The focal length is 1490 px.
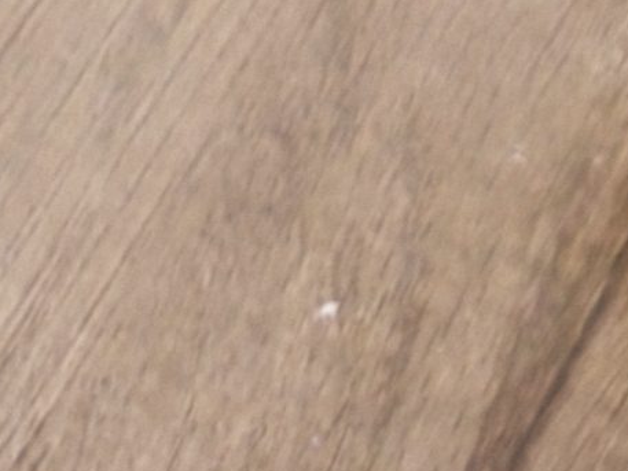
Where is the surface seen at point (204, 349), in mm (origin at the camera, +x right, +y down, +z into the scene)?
(-12, 13, 165)

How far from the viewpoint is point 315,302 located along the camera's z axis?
168mm

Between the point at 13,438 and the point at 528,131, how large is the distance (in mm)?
68

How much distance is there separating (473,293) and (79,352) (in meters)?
0.046

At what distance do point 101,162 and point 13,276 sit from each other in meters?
0.015

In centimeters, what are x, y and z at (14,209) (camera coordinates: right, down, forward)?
(-3.2, -0.3, 15.7)

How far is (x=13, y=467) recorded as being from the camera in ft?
0.525

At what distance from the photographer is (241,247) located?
0.541 ft

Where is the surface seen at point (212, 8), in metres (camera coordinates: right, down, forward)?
(-0.011, -0.025, 0.161)

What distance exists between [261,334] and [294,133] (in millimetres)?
23

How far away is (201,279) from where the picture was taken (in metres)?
0.164

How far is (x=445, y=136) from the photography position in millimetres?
171

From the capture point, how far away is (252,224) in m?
0.165

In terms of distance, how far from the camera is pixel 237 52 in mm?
163

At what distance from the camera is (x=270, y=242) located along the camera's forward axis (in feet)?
0.544

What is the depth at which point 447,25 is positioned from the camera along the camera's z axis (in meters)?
0.169
